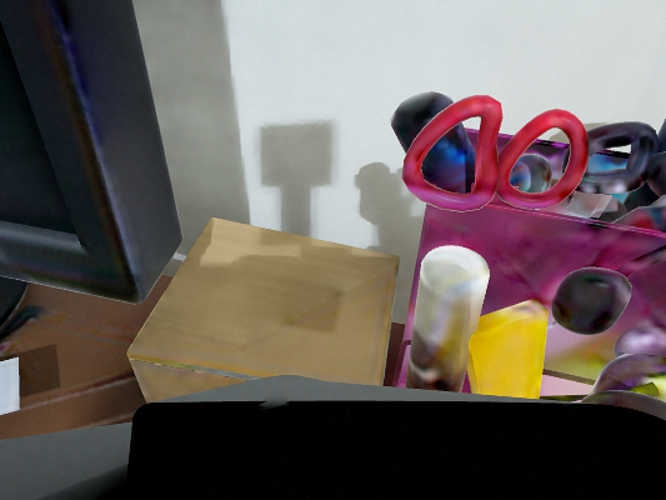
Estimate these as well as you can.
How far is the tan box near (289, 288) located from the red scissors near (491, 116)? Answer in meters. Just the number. 0.097
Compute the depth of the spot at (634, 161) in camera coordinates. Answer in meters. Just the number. 0.173
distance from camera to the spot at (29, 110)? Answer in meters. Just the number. 0.126
